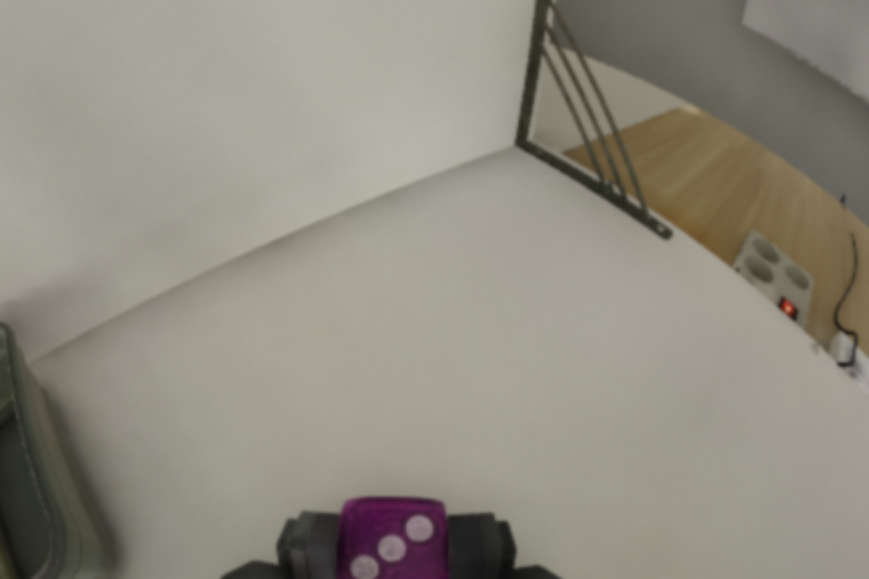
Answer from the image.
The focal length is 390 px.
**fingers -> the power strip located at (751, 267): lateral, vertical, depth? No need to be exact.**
right 14 in; up 4 in; forward 6 in

